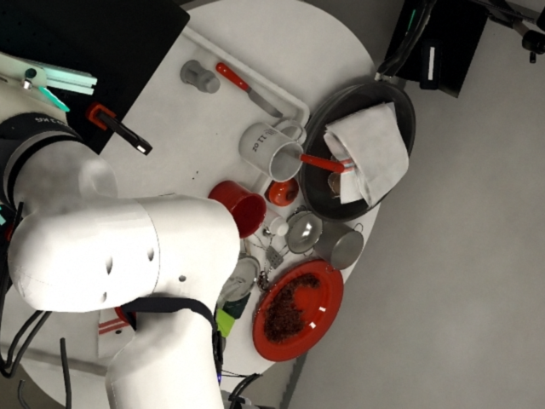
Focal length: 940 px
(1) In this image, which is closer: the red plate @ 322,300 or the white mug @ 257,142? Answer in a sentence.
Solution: Of the red plate @ 322,300 and the white mug @ 257,142, the lower depth value goes to the white mug.
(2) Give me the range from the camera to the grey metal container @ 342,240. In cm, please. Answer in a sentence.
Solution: The distance from the camera to the grey metal container @ 342,240 is 208 centimeters.
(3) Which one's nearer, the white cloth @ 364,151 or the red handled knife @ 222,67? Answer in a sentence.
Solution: Between the white cloth @ 364,151 and the red handled knife @ 222,67, the one that comes first in depth is the red handled knife.
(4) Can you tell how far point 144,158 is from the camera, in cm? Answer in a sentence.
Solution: The distance between the camera and point 144,158 comes out to 164 centimeters.
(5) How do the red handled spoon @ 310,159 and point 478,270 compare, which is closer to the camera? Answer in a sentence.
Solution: Checking the red handled spoon @ 310,159 against point 478,270, the one with less depth is the red handled spoon @ 310,159.
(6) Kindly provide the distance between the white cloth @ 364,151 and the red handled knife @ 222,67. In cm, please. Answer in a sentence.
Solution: The real-world distance between the white cloth @ 364,151 and the red handled knife @ 222,67 is approximately 40 centimeters.
